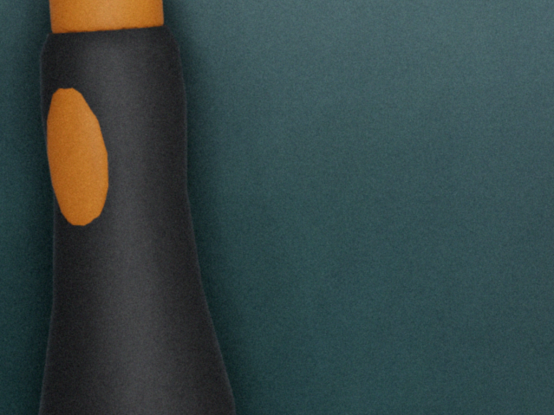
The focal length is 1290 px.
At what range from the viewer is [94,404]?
0.13m

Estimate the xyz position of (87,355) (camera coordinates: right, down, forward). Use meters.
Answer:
(-0.019, 0.015, 0.129)

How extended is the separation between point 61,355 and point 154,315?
0.01m

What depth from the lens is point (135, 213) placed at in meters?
0.13

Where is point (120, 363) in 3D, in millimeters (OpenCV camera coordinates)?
(-16, 16, 128)

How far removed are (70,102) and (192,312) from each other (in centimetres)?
2.5

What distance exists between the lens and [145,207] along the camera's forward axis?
0.420 ft

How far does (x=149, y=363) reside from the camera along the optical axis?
128mm

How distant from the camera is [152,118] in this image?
0.416 ft

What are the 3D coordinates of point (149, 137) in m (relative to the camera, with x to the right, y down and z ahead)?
(-0.013, -0.007, 0.127)

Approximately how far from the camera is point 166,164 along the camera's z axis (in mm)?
129

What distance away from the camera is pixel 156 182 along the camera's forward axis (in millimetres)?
128

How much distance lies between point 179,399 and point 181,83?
32 mm

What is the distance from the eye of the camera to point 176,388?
5.08 inches

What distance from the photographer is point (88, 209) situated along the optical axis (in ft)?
0.42
